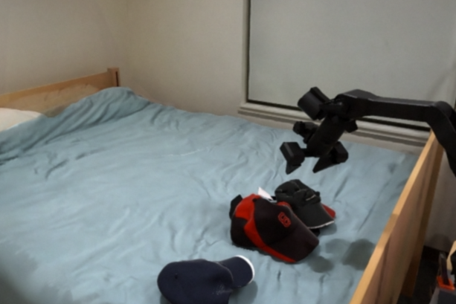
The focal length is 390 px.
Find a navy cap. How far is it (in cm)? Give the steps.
Location: (197, 285)
Endpoints: (160, 292), (243, 286)
Apparent size = sqrt((243 - 160)^2 + (292 - 286)^2) = 83 px
True size: about 19.1 cm
Depth = focal length * true size / apparent size = 390 * 19.1 / 83 = 89.7 cm
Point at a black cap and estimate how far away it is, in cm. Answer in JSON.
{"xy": [310, 213], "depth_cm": 121.2}
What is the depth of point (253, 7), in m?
2.511
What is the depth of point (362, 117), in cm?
232.6
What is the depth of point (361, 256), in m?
1.069
